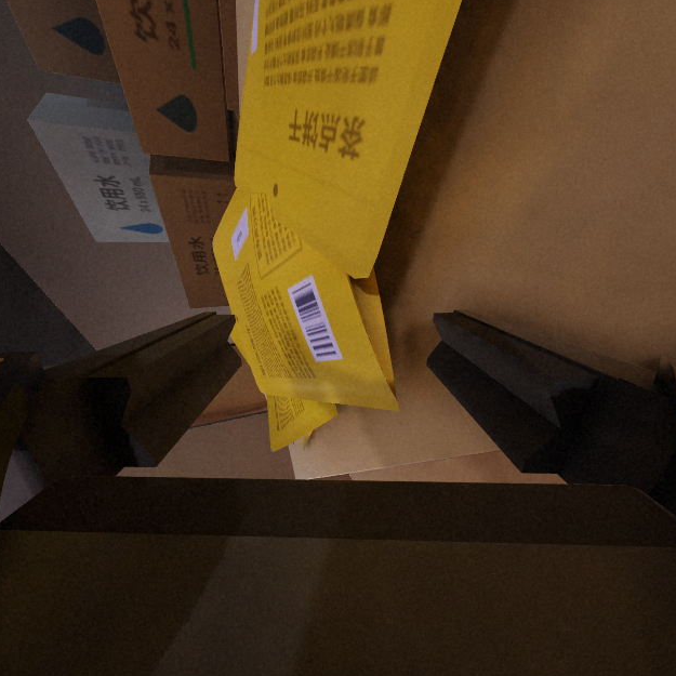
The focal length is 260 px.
From the viewpoint, the spot at pixel (43, 108) is farther than the brown carton at (150, 48) by approximately 36.8 cm.
The spot at pixel (396, 361) lies at roughly 15.4 cm from the camera.
From the camera's viewpoint, the farther of the spot at pixel (359, 348) and the spot at pixel (227, 452) is the spot at pixel (227, 452).
The camera sees the spot at pixel (202, 174) at a depth of 76.7 cm.
The distance of the brown carton at (150, 48) from the spot at pixel (227, 452) is about 110.8 cm.
The real-world distance between the spot at pixel (595, 304) and the spot at pixel (359, 348) is approximately 7.3 cm.
The spot at pixel (395, 93) appears at a camera distance of 7.0 cm.
The spot at pixel (595, 304) sits 7.3 cm from the camera.
